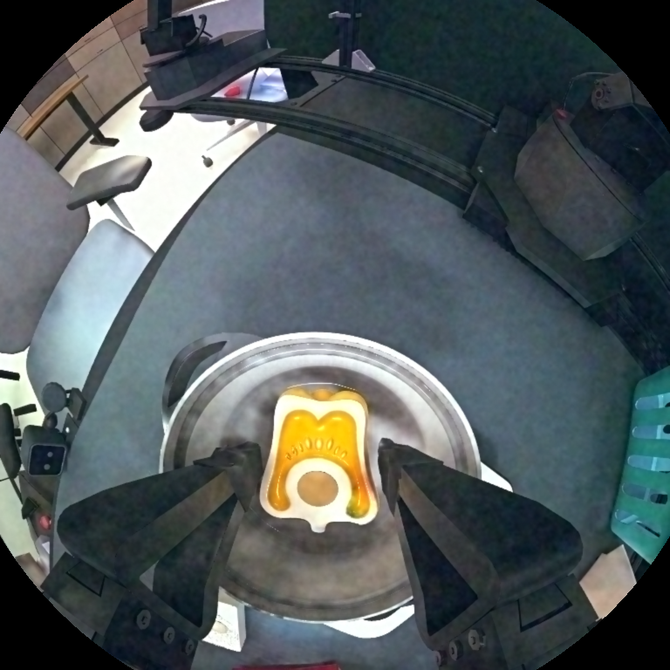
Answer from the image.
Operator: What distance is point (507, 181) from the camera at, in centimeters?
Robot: About 17.6 cm.
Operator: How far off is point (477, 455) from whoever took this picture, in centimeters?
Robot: About 7.7 cm.
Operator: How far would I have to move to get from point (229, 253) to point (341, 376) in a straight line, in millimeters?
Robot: About 135 mm.
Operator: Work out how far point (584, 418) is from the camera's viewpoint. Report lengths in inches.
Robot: About 6.5 in.
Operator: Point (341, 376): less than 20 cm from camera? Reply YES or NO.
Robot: YES.
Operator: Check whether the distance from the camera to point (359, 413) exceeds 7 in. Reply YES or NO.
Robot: NO.
